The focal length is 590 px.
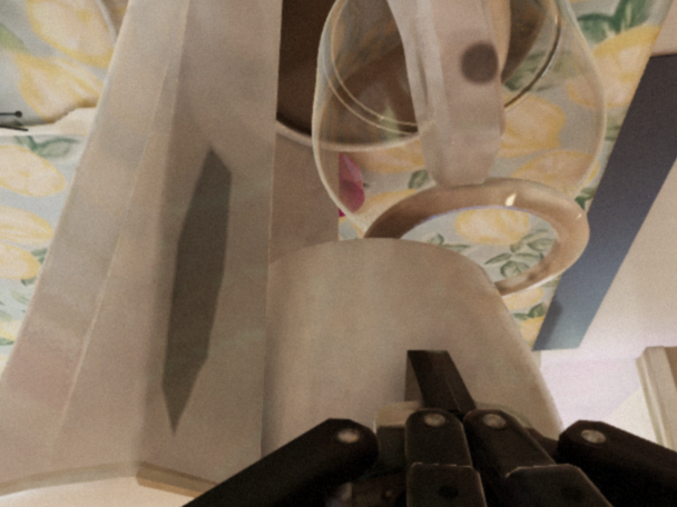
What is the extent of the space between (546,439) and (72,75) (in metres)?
0.412

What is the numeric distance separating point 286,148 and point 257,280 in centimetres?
21.3

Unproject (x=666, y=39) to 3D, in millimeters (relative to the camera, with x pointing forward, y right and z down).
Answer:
(1317, 729, -476)

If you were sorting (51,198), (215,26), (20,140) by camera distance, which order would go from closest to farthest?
(215,26) < (20,140) < (51,198)

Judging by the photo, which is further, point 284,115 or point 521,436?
point 284,115

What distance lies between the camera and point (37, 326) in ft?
0.649

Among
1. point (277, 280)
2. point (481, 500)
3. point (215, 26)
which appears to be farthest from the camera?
point (215, 26)

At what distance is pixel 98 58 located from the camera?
1.348 ft

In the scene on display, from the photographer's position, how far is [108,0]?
37.2 centimetres

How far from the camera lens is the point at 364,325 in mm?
192

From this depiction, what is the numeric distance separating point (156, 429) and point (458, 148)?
128 millimetres

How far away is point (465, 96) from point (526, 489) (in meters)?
0.130

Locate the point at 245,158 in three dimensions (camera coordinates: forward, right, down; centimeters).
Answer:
(22.0, -3.4, -3.5)

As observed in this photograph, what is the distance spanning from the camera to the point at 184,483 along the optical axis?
14.5 centimetres

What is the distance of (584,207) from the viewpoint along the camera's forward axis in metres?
0.565

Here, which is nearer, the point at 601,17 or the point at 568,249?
the point at 568,249

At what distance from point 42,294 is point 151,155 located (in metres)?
0.062

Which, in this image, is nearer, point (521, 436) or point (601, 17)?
point (521, 436)

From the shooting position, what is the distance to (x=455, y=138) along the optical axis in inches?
7.73

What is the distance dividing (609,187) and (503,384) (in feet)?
5.744

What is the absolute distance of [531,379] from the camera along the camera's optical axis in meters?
0.202

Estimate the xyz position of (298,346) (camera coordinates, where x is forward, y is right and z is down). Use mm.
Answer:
(193, -13, 30)

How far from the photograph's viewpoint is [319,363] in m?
0.186
